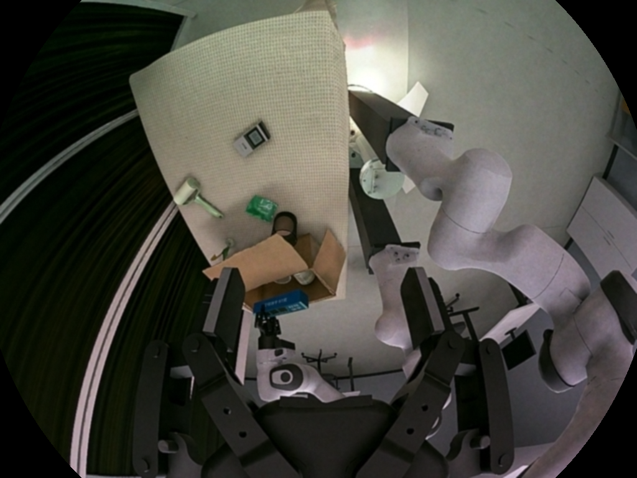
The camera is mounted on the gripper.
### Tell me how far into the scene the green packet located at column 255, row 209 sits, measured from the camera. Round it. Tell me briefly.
Depth: 76 cm.

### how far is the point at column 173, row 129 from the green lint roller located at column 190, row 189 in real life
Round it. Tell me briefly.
Somewhere around 20 cm.

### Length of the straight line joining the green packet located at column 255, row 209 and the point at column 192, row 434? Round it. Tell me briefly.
Best guess: 117 cm.

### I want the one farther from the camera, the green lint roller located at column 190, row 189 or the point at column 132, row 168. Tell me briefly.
Looks like the point at column 132, row 168.

